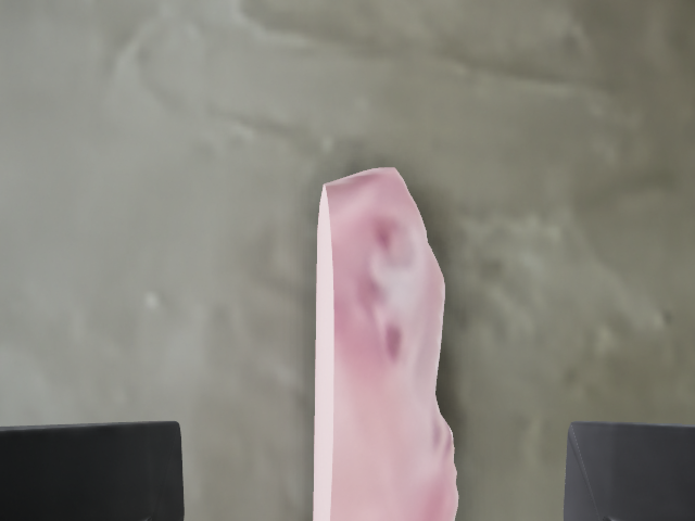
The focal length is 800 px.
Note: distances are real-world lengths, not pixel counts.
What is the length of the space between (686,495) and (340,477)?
7.5cm

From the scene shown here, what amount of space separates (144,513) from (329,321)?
6.6 centimetres

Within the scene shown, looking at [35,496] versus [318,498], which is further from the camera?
[318,498]

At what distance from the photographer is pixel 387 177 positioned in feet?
0.52

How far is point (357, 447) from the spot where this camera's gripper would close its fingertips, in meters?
0.04

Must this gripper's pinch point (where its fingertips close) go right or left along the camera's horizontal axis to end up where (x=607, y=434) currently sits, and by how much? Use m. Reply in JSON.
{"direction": "right", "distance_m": 0.024}

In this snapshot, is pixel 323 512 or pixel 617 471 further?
pixel 323 512

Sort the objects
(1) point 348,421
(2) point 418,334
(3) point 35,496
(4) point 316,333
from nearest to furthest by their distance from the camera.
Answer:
(3) point 35,496 < (1) point 348,421 < (2) point 418,334 < (4) point 316,333

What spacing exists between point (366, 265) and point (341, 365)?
0.067ft

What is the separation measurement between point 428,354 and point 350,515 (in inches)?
1.44

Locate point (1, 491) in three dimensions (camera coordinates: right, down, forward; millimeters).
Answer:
(-22, 15, 51)

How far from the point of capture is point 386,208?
0.15 metres

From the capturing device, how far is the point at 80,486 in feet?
0.21

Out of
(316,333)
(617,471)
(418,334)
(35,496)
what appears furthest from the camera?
(316,333)

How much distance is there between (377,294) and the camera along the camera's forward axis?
145mm

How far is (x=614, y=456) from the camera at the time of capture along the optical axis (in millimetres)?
80

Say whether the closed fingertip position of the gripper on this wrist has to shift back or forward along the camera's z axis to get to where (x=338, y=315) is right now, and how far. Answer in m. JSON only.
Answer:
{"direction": "forward", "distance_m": 0.036}

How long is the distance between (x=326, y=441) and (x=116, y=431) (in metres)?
0.08

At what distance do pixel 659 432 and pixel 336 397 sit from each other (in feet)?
0.23

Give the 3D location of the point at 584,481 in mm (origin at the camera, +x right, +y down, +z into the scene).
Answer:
(27, 25, 90)

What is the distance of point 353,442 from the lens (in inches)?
5.22

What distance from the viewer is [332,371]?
0.13 metres

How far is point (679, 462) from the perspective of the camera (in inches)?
2.61

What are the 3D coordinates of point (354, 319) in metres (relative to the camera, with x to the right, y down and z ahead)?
(0.001, 0.010, 0.138)

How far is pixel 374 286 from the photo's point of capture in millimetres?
144

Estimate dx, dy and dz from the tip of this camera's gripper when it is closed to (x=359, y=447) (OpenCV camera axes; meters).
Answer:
(-0.001, 0.005, 0.034)

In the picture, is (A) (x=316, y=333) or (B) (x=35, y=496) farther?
(A) (x=316, y=333)
